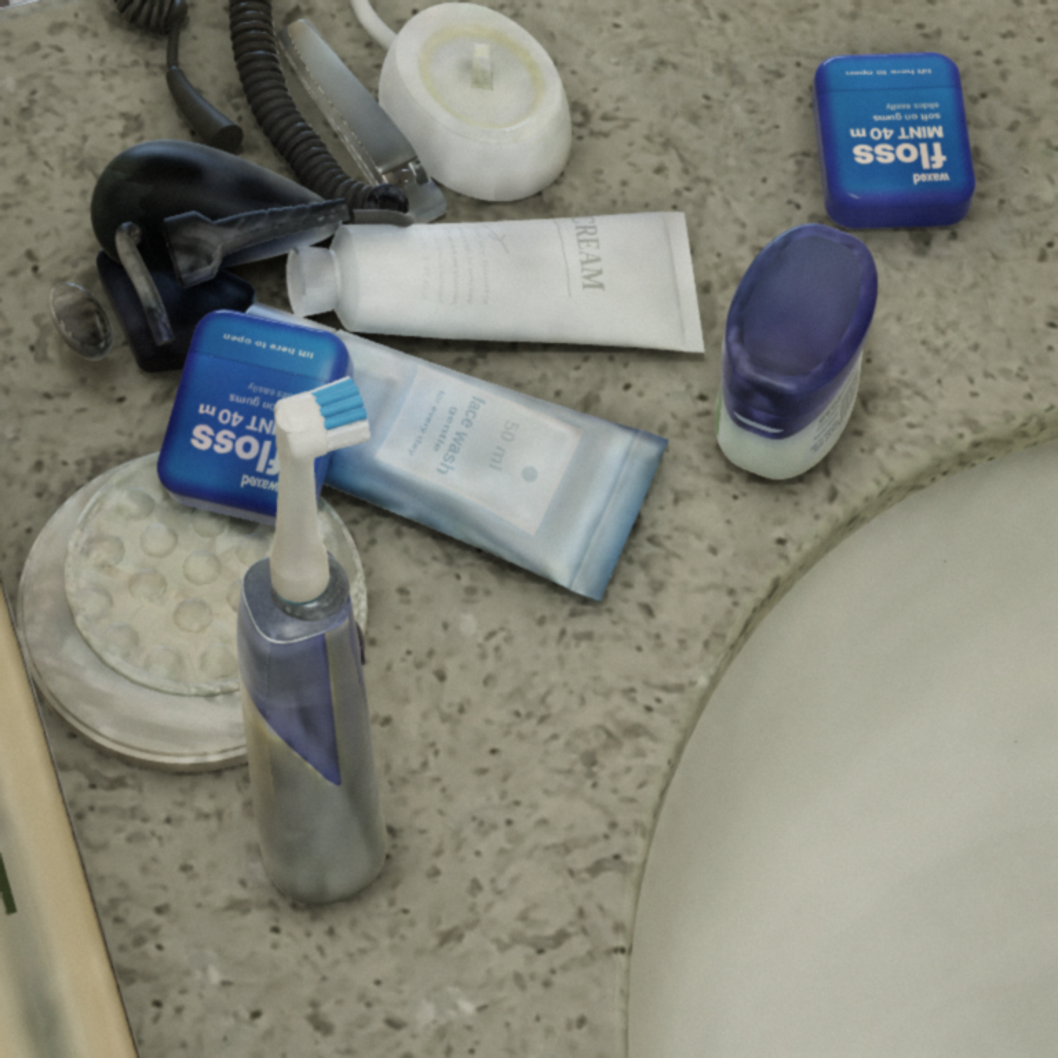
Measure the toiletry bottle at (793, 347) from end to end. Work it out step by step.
Real span: about 6.9 cm
Opposite edges: (765, 476), (820, 224)
Span in pixels = sqrt((820 - 765)^2 + (476 - 224)^2) = 258 px
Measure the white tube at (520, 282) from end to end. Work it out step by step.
Real span: about 10.1 cm
Opposite edges: (337, 282), (693, 282)
Span in pixels = 693 - 337 = 356 px
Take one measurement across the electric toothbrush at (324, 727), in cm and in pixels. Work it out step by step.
Real span: about 2.9 cm
Opposite edges: (245, 736), (370, 722)
Span in pixels = sqrt((370 - 245)^2 + (736 - 722)^2) = 126 px
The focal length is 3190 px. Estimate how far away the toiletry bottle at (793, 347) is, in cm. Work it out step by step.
Distance from the camera = focal length * real span / span in pixels = 3190 * 6.9 / 258 = 85.3 cm
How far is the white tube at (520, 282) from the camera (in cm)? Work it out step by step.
Distance from the camera = focal length * real span / span in pixels = 3190 * 10.1 / 356 = 90.5 cm
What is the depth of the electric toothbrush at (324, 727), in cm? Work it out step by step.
Distance from the camera = focal length * real span / span in pixels = 3190 * 2.9 / 126 = 73.4 cm
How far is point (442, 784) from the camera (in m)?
0.821
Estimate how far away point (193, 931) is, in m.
0.801
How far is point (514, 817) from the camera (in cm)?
81.7
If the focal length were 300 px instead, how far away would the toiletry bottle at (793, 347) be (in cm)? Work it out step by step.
Distance from the camera = focal length * real span / span in pixels = 300 * 6.9 / 258 = 8.0 cm
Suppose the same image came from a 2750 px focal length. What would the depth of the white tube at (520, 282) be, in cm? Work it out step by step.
Distance from the camera = focal length * real span / span in pixels = 2750 * 10.1 / 356 = 78.0 cm
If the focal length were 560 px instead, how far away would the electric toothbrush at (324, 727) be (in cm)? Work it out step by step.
Distance from the camera = focal length * real span / span in pixels = 560 * 2.9 / 126 = 12.9 cm
